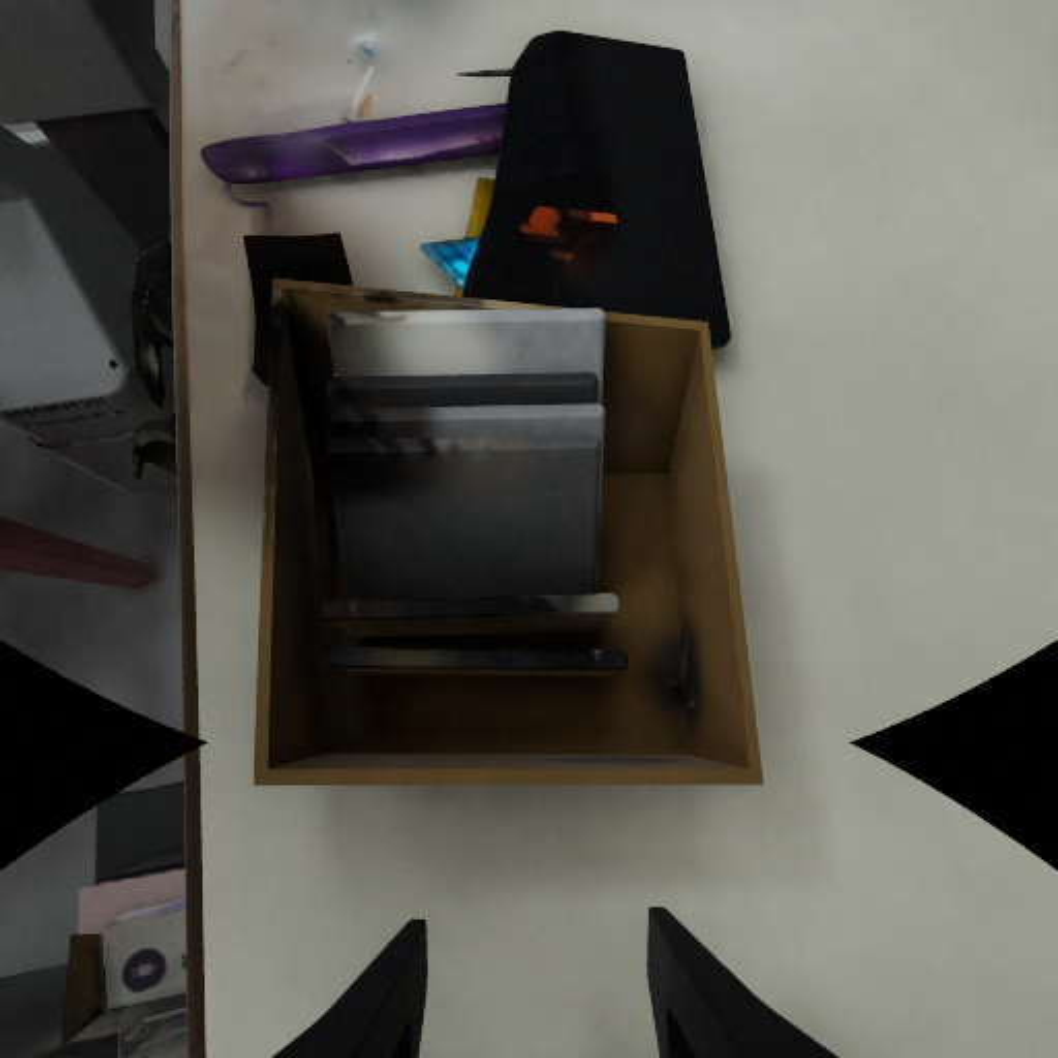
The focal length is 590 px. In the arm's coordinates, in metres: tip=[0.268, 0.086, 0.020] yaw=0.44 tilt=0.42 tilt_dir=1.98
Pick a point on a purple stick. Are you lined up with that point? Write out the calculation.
Purple stick: at (474, 133)
Spot straight below the gripper: (530, 862)
Offset right in the image ≈ -0.023 m
Offset up in the image ≈ 0.257 m
Image right, in the arm's axes = (cos(yaw), sin(yaw)) = (cos(0.44), sin(0.44)) = (0.905, 0.426)
Image up, in the arm's axes = (-sin(yaw), cos(yaw)) = (-0.426, 0.905)
Move = offset right × image right + offset up × image up = -0.023 × (0.905, 0.426) + 0.257 × (-0.426, 0.905) = (-0.130, 0.223) m
Target = tip + move = (0.268, 0.086) + (-0.130, 0.223) = (0.138, 0.309) m
Length of the move = √((-0.130)² + 0.223²) = 0.258 m
Lined up (within 0.02 m)? 0.258 ≥ 0.02, so no
